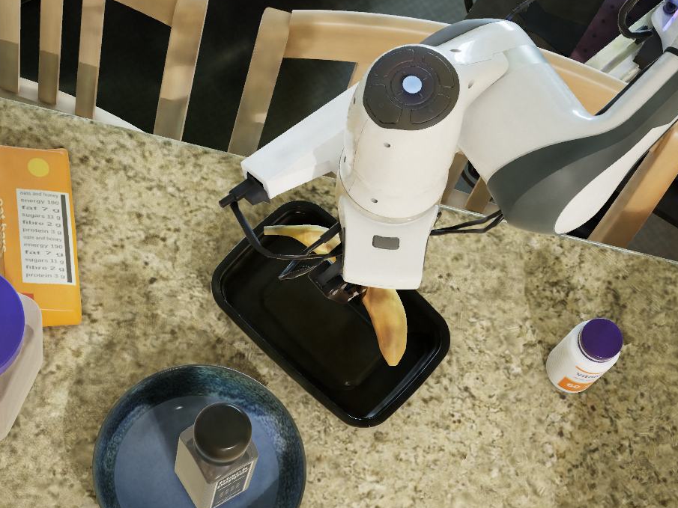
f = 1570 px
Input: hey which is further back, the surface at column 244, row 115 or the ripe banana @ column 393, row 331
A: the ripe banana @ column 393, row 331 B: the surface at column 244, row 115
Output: B
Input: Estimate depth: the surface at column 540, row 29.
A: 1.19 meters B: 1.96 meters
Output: B
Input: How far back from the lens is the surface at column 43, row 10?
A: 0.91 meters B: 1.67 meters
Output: B
